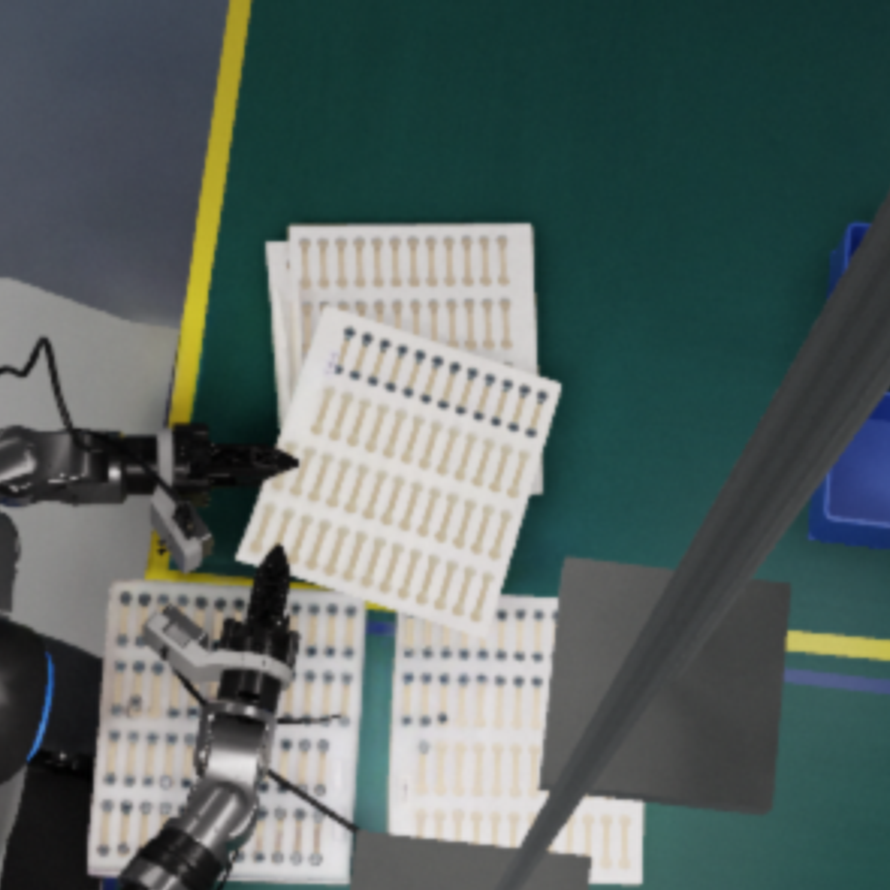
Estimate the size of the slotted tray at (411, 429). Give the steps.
Physical span ≈ 21.2 cm
Opposite edges: (280, 432), (524, 509)
Span in the image = √((524 - 280)² + (509 - 432)²) = 256 px
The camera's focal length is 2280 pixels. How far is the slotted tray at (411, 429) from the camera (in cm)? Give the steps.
Depth = focal length × physical span / span in the image = 2280 × 21.2 / 256 = 188.8 cm
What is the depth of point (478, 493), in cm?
190.8
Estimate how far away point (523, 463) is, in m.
1.933
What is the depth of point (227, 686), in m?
1.795
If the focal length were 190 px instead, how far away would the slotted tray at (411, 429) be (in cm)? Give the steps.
Depth = focal length × physical span / span in the image = 190 × 21.2 / 256 = 15.7 cm
